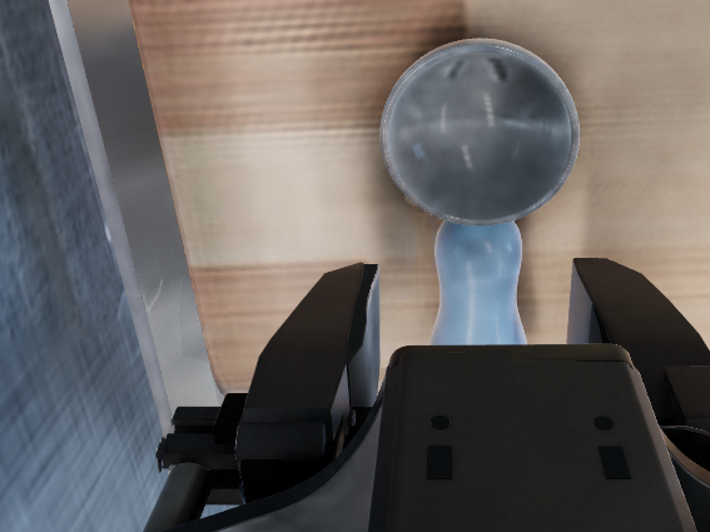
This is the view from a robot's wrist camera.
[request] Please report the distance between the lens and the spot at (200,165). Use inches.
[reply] 6.7 inches
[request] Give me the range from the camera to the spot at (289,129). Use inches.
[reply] 6.5 inches
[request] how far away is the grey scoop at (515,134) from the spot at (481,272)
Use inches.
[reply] 1.1 inches
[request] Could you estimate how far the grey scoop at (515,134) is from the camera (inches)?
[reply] 6.1 inches
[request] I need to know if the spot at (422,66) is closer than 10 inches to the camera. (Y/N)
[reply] Y
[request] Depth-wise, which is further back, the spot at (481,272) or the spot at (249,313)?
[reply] the spot at (249,313)
